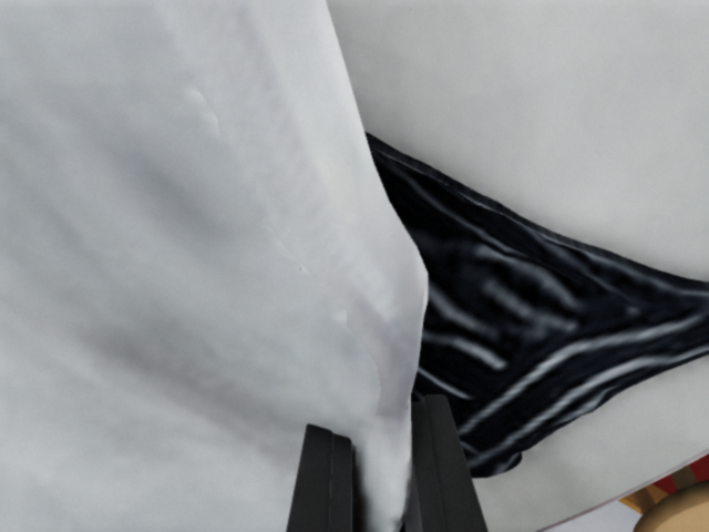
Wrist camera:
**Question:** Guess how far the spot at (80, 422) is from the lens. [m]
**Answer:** 0.122

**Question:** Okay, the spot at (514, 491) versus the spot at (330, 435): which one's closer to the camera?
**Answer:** spot at (330, 435)

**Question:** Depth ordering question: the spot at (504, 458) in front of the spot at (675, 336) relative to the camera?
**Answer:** no

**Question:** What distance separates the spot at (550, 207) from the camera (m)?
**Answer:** 0.126

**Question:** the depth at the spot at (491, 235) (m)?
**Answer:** 0.123

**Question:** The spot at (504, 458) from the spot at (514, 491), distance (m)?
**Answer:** 0.037

